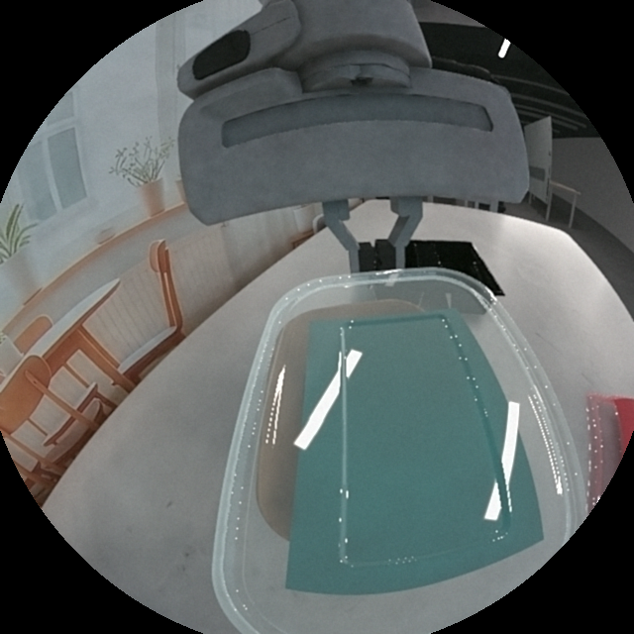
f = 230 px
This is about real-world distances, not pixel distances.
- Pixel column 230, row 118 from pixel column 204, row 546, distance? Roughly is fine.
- 11 inches
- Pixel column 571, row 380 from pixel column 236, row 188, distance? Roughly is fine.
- 13 inches
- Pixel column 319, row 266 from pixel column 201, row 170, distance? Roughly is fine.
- 11 inches
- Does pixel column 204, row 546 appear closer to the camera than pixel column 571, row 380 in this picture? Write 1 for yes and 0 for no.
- 1
